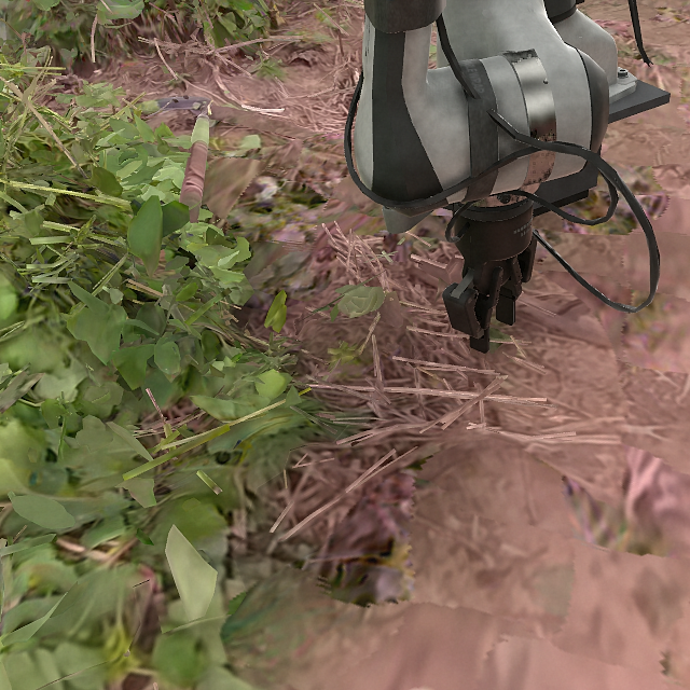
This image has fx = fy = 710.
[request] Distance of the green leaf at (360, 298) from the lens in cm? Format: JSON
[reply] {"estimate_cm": 78.8}
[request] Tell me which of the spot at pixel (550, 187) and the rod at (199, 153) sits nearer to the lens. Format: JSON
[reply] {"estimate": "spot at pixel (550, 187)"}
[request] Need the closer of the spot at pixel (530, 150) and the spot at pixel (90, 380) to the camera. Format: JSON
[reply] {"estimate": "spot at pixel (530, 150)"}
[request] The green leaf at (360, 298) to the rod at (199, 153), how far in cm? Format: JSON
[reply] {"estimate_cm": 44.7}
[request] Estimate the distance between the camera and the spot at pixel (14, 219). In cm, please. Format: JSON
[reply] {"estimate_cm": 81.2}
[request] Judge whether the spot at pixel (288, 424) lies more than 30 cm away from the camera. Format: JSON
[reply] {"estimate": true}
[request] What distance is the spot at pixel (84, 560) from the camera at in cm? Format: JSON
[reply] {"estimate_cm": 58.1}
